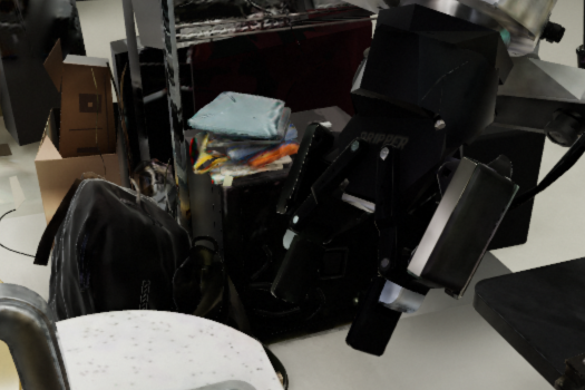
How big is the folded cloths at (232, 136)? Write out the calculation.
Physical span: about 22.5 cm
Edges: (189, 149), (288, 120)
Span in the image = sqrt((288 - 189)^2 + (149 - 120)^2) = 103 px
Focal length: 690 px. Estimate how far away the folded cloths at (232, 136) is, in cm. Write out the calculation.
Depth = focal length * physical span / span in the image = 690 * 22.5 / 103 = 150.7 cm
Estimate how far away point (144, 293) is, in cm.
137.7
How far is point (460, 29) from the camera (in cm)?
33.6
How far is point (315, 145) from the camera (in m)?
0.408
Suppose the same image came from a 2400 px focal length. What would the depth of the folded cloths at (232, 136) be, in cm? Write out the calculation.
Depth = focal length * physical span / span in the image = 2400 * 22.5 / 103 = 524.3 cm
